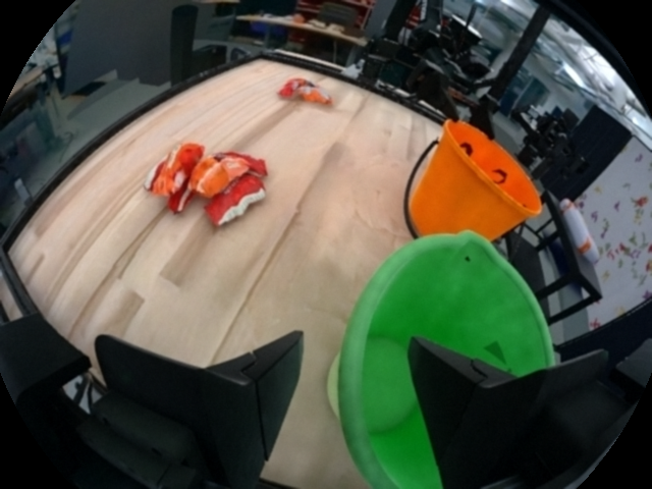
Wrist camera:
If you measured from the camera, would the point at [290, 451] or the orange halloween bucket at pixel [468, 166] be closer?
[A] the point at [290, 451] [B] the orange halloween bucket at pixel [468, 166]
A

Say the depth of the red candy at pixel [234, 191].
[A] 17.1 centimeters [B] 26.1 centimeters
B

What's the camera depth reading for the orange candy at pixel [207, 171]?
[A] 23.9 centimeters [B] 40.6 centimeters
A

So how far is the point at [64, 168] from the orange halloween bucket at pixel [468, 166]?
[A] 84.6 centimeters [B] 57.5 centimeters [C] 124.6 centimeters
B

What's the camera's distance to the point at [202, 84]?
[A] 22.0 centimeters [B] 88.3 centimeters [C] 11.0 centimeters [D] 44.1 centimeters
D

